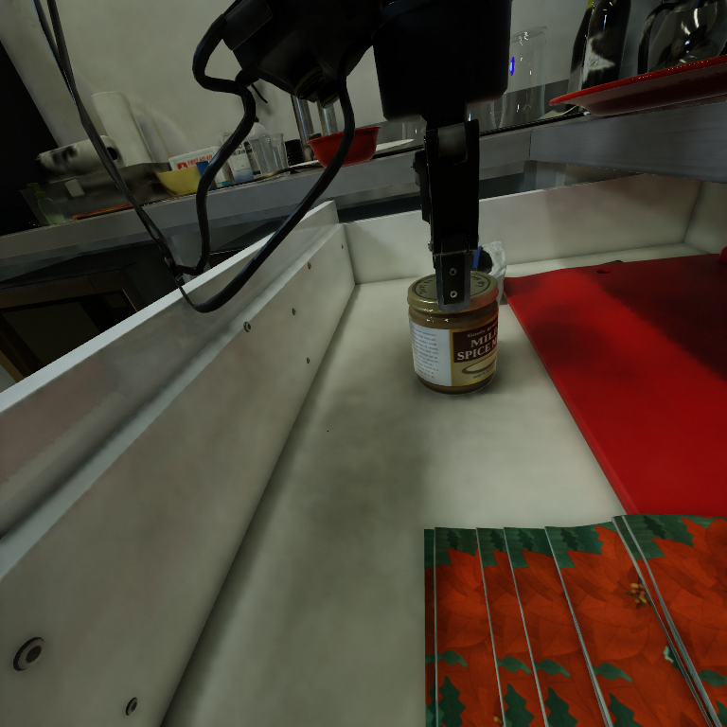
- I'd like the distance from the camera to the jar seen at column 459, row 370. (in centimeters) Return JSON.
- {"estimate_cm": 27.0}
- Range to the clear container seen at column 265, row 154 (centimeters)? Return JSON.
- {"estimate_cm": 102.2}
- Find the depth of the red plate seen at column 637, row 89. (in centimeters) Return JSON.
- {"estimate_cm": 28.0}
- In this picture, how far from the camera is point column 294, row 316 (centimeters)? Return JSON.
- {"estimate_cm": 31.7}
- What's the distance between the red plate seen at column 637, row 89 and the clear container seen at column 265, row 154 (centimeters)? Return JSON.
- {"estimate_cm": 100.3}
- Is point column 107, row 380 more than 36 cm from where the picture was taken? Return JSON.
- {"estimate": false}
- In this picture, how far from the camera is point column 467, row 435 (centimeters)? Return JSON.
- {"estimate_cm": 24.9}
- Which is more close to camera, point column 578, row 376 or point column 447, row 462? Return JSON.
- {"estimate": "point column 447, row 462"}
